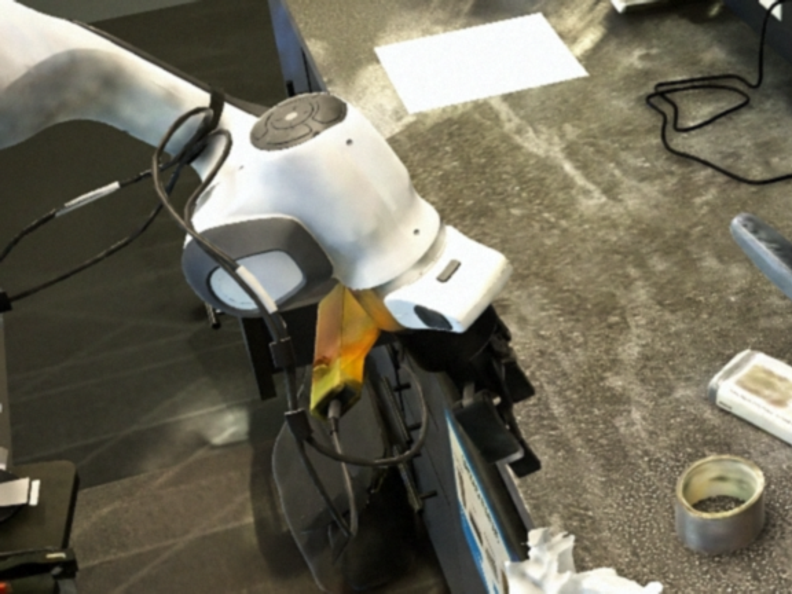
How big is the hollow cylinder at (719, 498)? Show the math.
Real size: about 9.4 cm
Opposite edges: (719, 455), (719, 554)
Size in the image = 554 - 455 = 99 px
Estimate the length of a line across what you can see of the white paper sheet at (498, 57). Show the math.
Real size: about 26.3 cm
Opposite edges: (391, 81), (563, 44)
Size in the image = sqrt((563 - 391)^2 + (81 - 44)^2) = 176 px
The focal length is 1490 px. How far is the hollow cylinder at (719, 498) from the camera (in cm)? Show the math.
Distance = focal length * real size / size in the image = 1490 * 9.4 / 99 = 141.5 cm
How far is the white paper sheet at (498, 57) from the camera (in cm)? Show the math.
Distance = focal length * real size / size in the image = 1490 * 26.3 / 176 = 222.7 cm
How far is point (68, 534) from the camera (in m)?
1.573
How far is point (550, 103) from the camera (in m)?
2.088
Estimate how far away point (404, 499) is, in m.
2.488
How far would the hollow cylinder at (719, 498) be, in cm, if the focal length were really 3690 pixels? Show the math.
Distance = focal length * real size / size in the image = 3690 * 9.4 / 99 = 350.4 cm
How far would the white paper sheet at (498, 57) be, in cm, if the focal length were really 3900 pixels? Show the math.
Distance = focal length * real size / size in the image = 3900 * 26.3 / 176 = 582.8 cm
